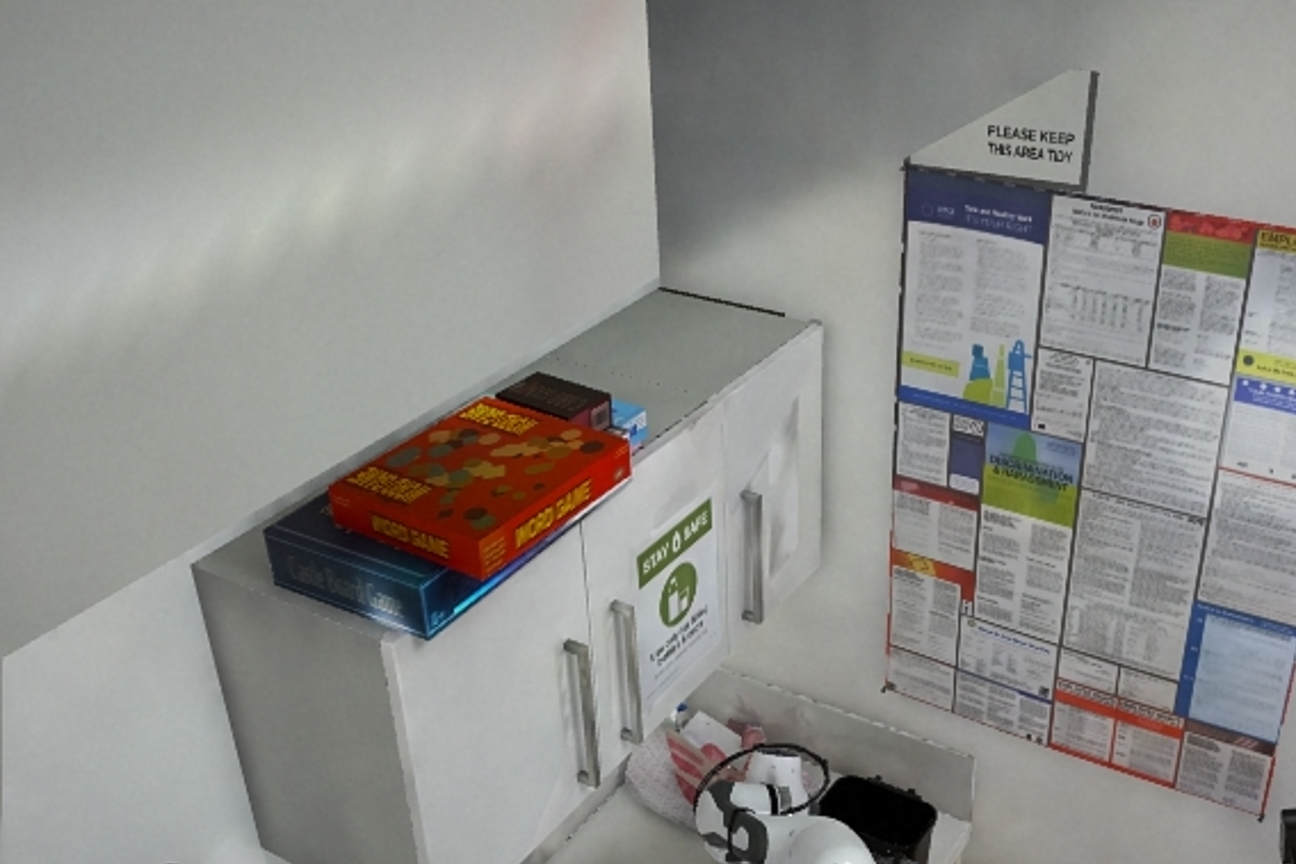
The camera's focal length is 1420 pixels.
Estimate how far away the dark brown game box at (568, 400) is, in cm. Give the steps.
Actual size: about 13.5 cm
Endpoints: (513, 384), (611, 413)
Size in the image = sqrt((611 - 513)^2 + (413 - 384)^2) = 102 px
Depth = focal length * actual size / size in the image = 1420 * 13.5 / 102 = 187.9 cm
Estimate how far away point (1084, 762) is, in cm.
241.7
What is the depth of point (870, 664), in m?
2.578
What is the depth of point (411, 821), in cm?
169.4
